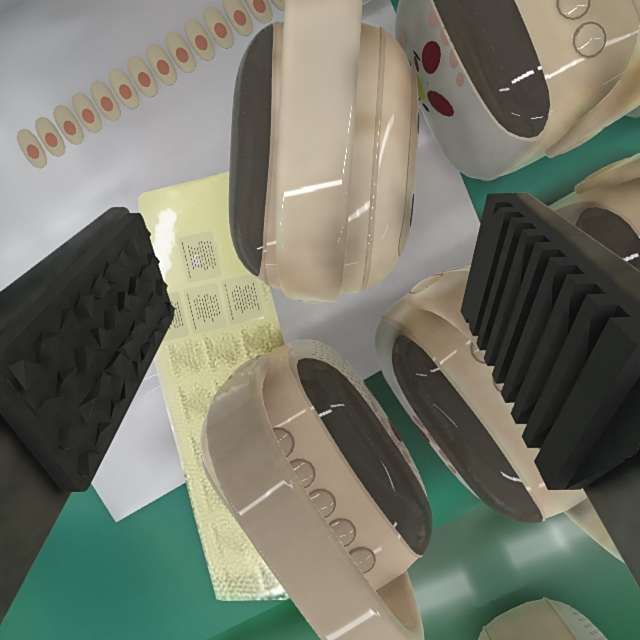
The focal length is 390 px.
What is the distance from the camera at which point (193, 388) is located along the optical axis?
0.226 meters

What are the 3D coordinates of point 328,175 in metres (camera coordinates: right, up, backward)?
(0.002, 0.038, -0.101)

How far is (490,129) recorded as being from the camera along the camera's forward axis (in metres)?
0.158

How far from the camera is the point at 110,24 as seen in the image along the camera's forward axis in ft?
0.719

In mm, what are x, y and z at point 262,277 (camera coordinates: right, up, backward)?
(-23, 17, -152)

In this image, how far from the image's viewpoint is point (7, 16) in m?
0.220

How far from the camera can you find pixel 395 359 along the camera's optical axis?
15.3cm

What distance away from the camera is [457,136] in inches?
7.02

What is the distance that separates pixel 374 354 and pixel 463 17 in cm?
15.8

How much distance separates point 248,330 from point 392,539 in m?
0.129

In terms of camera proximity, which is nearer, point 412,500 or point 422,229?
point 412,500

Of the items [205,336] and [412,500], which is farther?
[205,336]

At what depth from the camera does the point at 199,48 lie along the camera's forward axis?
0.713 feet

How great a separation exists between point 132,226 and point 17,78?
248 millimetres

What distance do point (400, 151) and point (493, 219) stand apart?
0.094m

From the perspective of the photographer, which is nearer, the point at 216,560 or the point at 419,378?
the point at 419,378

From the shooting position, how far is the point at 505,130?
0.153 m
